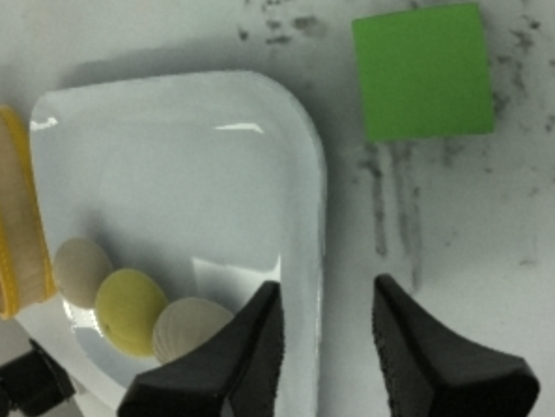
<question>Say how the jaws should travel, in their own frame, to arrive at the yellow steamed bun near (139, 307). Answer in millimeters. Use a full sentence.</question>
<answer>It's 94 millimeters to the left, 34 millimeters down and 28 millimeters forward in the gripper's frame.</answer>
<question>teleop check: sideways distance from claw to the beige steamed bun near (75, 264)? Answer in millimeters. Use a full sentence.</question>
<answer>The side offset from the fingertips to the beige steamed bun near (75, 264) works out to 147 millimeters to the left.</answer>
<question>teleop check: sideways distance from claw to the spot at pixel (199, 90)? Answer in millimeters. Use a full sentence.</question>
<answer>The side offset from the fingertips to the spot at pixel (199, 90) works out to 51 millimeters to the left.</answer>
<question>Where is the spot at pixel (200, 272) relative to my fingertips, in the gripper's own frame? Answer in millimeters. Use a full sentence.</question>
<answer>Shift 62 millimeters to the left, 18 millimeters down and 43 millimeters forward.</answer>
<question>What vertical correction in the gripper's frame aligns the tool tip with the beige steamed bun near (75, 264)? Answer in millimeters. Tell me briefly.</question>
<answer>Move the gripper 25 millimeters down.</answer>
